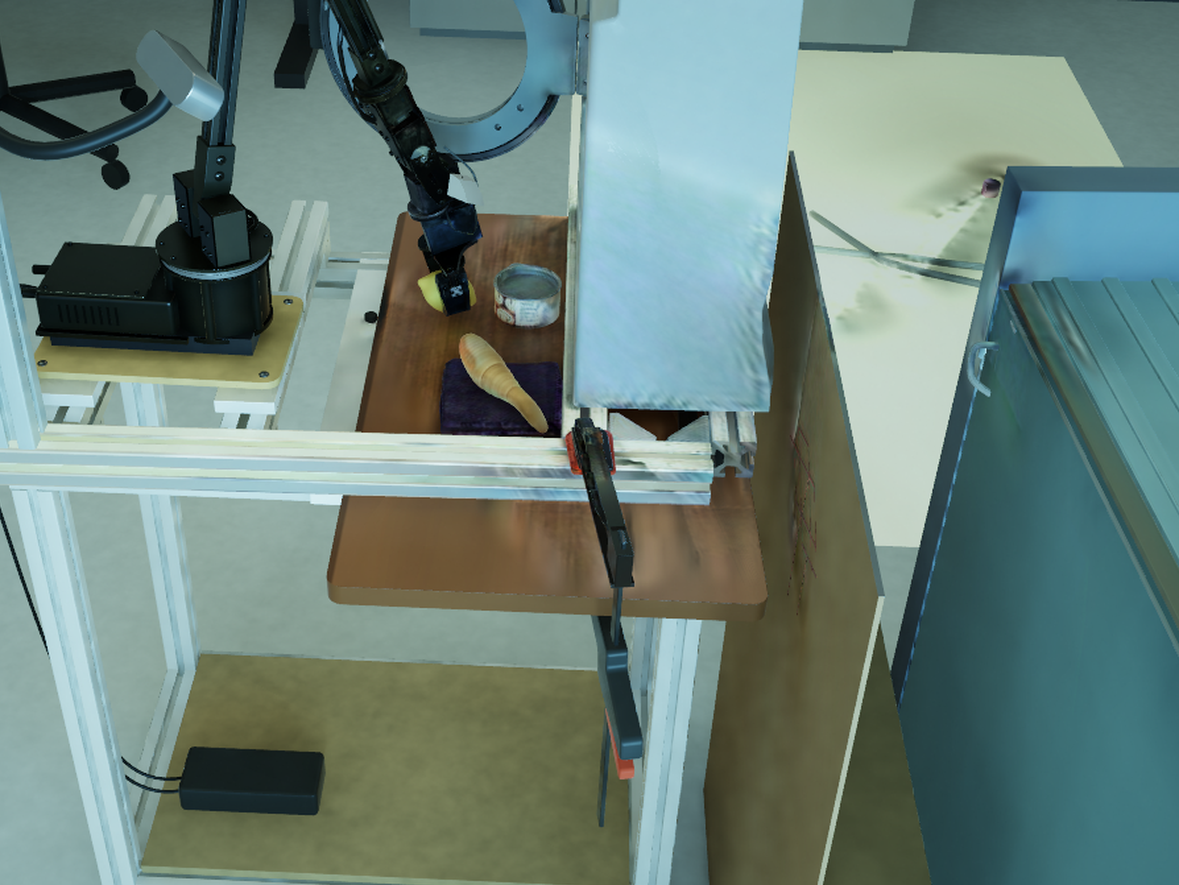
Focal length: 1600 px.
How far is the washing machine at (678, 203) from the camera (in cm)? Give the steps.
Real size: about 16.1 cm
Endpoints: (576, 200), (780, 206)
Apparent size = sqrt((780 - 576)^2 + (206 - 200)^2) = 204 px
Distance from the camera = focal length * real size / apparent size = 1600 * 16.1 / 204 = 126.3 cm
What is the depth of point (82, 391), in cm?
135.9
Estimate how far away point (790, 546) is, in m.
1.392
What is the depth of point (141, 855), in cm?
180.8
